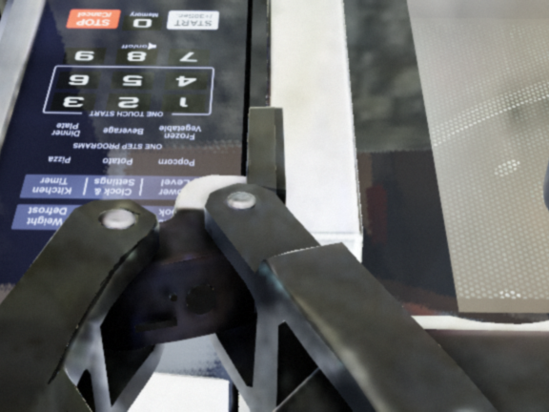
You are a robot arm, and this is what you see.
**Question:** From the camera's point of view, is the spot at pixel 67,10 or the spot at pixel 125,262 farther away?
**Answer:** the spot at pixel 67,10

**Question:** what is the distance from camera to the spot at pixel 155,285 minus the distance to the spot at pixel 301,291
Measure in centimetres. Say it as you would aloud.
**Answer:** two centimetres

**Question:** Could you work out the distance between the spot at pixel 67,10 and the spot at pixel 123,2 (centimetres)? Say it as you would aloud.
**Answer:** two centimetres

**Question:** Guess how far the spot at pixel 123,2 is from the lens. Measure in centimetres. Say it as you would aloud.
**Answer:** thirty-two centimetres

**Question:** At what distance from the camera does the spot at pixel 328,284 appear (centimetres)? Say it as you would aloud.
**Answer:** ten centimetres

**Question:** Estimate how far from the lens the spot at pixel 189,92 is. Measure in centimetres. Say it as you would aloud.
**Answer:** twenty-nine centimetres

